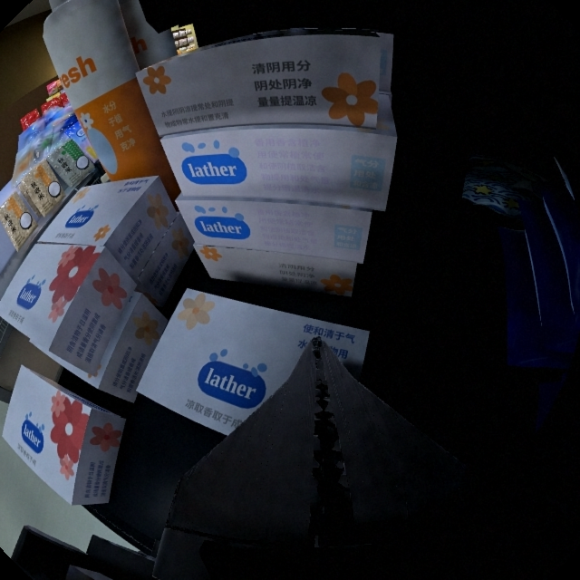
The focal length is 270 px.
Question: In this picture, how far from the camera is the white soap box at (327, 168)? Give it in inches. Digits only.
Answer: 3.8

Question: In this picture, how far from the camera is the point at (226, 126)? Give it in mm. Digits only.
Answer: 92

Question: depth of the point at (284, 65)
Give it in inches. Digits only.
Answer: 2.6

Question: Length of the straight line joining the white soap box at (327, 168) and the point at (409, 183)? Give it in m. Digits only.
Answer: 0.172

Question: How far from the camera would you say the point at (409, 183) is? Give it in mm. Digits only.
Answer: 224

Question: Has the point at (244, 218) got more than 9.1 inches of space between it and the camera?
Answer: no

